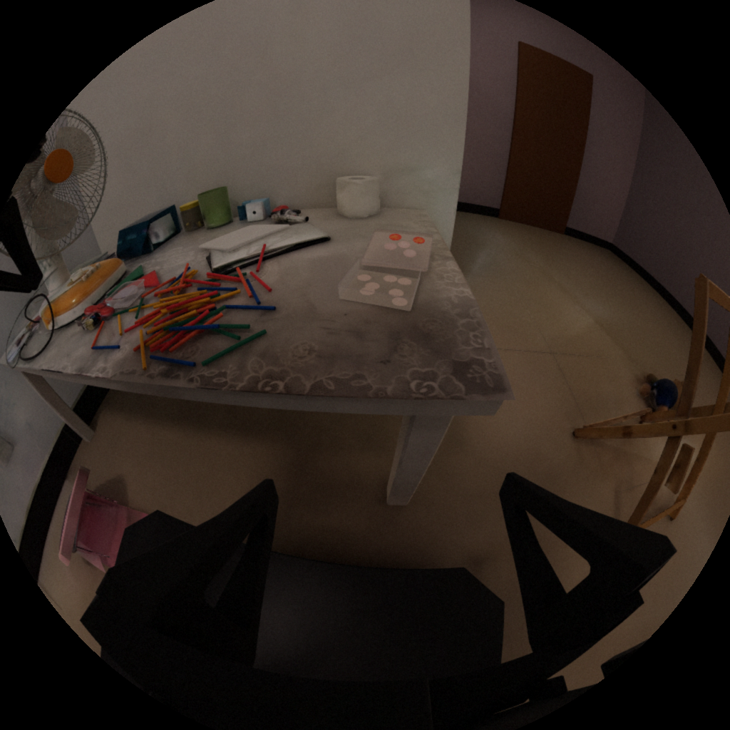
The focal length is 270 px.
I'd like the distance from the camera to the green cup located at <212, 202>. (Unit: centimeters) No need to be exact. Reply in plain English.
About 52 cm from the camera.
How much farther away does the folding wooden stand located at <596, 428> sit than the translucent plastic box located at <394, 249>, in centimeters? No need to be exact. Reply in plain English.
The folding wooden stand located at <596, 428> sits 18 cm further back.
What distance separates pixel <524, 583> from the camera, in centimeters? No need to be exact. Reply in plain English.
Around 7 cm.
I want to know how far the white paper roll located at <358, 190> is from the camera. (Unit: centimeters) No need to be exact. Reply in plain English.
I'd estimate 50 cm.
